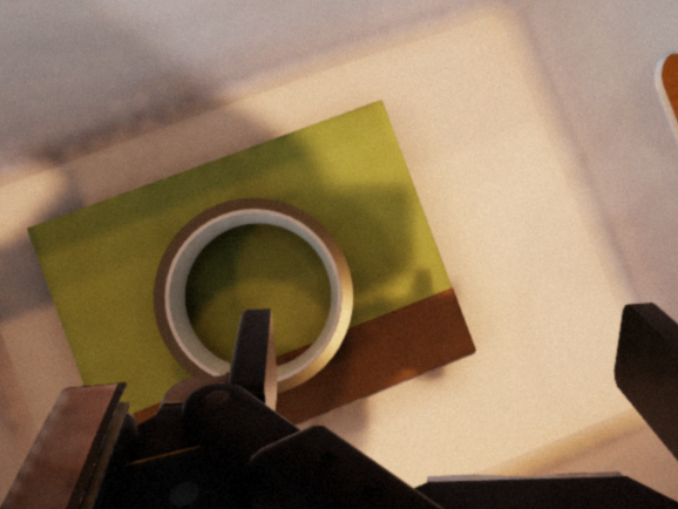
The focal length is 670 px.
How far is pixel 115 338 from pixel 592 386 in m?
0.274

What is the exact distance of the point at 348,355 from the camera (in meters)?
0.354

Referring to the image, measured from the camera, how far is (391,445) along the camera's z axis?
391mm

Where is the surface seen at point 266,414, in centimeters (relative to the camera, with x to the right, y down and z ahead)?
(-1.2, 2.6, 10.9)

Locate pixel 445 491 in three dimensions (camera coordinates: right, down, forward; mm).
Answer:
(15, 34, 96)

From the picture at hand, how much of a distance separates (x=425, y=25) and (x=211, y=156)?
0.149 metres

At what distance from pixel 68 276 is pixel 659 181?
0.304 m

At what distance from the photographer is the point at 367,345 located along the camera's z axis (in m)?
0.355

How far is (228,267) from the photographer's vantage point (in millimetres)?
352

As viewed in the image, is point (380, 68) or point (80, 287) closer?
point (80, 287)

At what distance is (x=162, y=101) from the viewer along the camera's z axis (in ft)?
1.233

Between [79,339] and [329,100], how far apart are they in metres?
0.192

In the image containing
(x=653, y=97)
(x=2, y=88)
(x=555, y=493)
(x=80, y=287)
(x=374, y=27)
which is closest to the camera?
(x=555, y=493)

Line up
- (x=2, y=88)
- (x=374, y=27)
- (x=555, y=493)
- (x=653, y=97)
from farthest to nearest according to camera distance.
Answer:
1. (x=374, y=27)
2. (x=653, y=97)
3. (x=2, y=88)
4. (x=555, y=493)

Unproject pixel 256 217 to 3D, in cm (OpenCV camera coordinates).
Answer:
(-4.0, -1.8, 32.6)

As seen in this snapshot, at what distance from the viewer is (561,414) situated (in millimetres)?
398

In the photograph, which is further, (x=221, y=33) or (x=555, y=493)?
(x=221, y=33)

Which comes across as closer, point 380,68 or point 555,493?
point 555,493

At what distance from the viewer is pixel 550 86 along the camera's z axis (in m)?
0.400

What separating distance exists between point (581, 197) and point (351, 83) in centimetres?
15.4

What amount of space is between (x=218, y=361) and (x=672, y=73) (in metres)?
0.318

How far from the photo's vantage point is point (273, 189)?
356 mm

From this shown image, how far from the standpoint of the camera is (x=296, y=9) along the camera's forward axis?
329 mm
